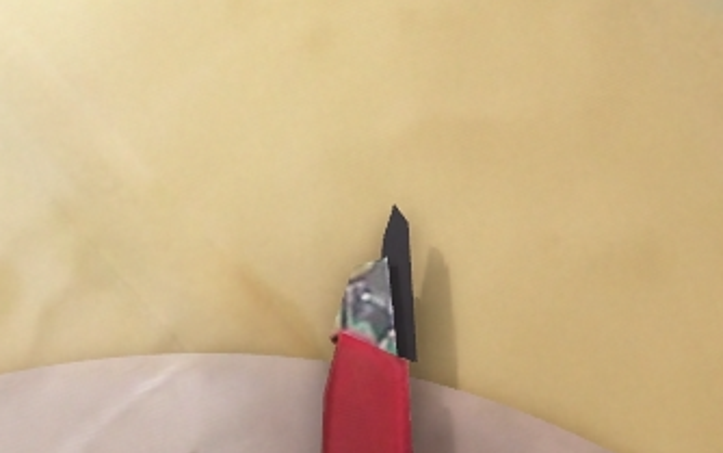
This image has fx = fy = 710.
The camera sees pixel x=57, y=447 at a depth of twenty-four centimetres.
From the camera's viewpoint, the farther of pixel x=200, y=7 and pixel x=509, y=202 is pixel x=200, y=7.
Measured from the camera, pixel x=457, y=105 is thirty centimetres away.
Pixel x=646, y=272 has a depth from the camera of twenty-six centimetres.
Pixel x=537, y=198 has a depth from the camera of twenty-eight centimetres.
